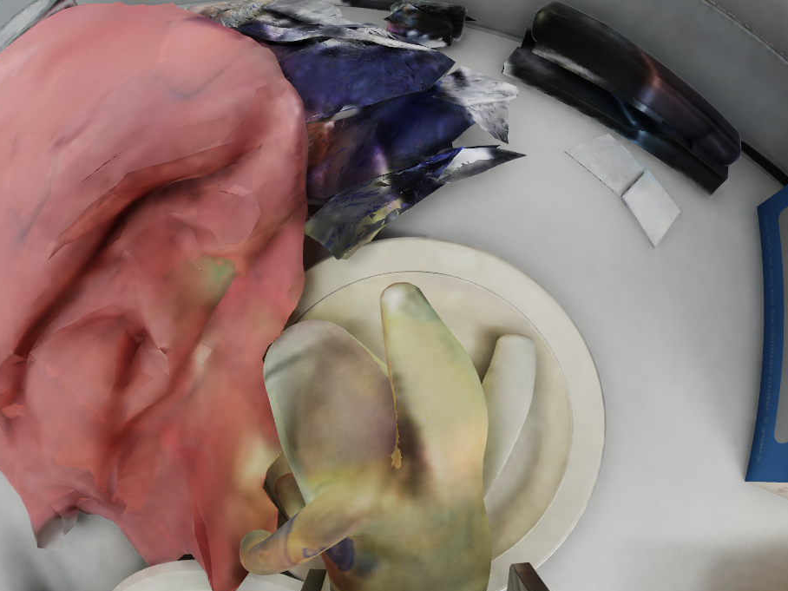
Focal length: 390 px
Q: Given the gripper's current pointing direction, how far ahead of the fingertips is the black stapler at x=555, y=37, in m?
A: Roughly 0.041 meters.
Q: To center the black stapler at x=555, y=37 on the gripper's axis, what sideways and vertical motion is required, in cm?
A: Right: 8.9 centimeters / up: 27.1 centimeters.
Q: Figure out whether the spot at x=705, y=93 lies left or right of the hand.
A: Right.
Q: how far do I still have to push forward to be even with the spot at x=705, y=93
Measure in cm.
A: Roughly 5.2 centimeters.
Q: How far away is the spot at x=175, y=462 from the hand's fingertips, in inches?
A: Roughly 4.1 inches.
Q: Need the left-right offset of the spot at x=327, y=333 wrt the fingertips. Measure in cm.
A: Left: 3.1 centimeters.
